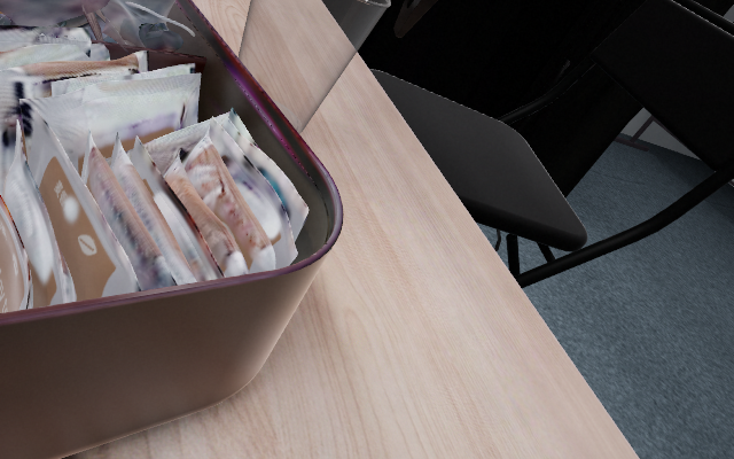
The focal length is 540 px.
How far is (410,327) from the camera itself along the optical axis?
242 mm

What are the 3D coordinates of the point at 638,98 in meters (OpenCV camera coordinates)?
(0.473, -0.229, 0.936)

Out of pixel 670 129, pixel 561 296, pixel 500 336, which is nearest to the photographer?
pixel 500 336

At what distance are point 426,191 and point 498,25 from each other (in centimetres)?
158.5

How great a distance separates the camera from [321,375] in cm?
19.9

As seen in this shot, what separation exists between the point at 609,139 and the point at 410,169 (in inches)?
70.61

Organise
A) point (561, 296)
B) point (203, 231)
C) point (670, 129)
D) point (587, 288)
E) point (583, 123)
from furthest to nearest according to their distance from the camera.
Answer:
point (583, 123)
point (587, 288)
point (561, 296)
point (670, 129)
point (203, 231)

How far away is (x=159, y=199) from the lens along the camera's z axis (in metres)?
0.156

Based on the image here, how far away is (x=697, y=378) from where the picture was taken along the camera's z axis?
5.412ft

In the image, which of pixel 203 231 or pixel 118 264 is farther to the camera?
pixel 203 231

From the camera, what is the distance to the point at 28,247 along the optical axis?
129 mm

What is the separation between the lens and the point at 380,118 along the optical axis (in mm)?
404

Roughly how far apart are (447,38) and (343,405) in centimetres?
167.2

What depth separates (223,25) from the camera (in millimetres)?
399

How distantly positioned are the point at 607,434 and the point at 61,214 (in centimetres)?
24.2

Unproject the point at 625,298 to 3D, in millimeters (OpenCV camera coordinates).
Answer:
(882, 237, 1832)

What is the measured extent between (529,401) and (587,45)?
1776mm

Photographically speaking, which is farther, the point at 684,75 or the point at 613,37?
the point at 613,37

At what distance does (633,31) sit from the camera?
3.315ft

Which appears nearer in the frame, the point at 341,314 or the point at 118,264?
the point at 118,264

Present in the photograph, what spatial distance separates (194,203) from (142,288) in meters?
0.034

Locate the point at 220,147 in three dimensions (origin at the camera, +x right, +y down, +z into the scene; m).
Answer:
(-0.051, -0.029, 0.187)

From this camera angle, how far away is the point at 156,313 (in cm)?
11.6
